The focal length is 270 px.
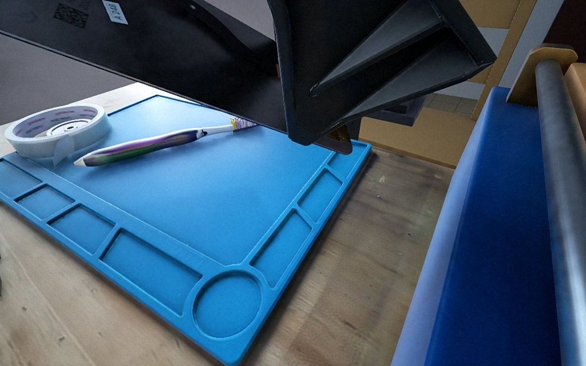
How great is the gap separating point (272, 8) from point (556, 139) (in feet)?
0.305

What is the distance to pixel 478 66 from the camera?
3.00 inches

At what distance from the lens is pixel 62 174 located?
0.875 ft

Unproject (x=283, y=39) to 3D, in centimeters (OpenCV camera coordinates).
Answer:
(-0.3, -3.9, 7.2)

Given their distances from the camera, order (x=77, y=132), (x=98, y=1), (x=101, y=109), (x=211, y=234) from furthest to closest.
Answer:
(x=101, y=109) → (x=77, y=132) → (x=211, y=234) → (x=98, y=1)

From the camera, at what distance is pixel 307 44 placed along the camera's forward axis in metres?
0.083

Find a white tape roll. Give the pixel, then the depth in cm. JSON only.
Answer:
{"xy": [59, 145], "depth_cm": 27.4}

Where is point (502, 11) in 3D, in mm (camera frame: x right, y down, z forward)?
(716, -587, 909)

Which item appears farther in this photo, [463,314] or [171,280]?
[171,280]

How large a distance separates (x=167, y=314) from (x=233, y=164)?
152 millimetres

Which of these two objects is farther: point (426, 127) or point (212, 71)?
point (426, 127)

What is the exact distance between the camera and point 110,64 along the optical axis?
9.0 centimetres

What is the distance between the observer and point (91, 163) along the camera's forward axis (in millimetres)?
263

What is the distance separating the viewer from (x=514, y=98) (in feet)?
0.530

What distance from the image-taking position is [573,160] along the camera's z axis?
0.234ft

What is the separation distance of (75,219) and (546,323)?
11.21 inches

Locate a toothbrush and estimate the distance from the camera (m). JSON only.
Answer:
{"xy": [171, 138], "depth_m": 0.288}

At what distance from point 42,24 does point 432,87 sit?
12.4 centimetres

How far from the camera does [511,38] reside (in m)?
0.921
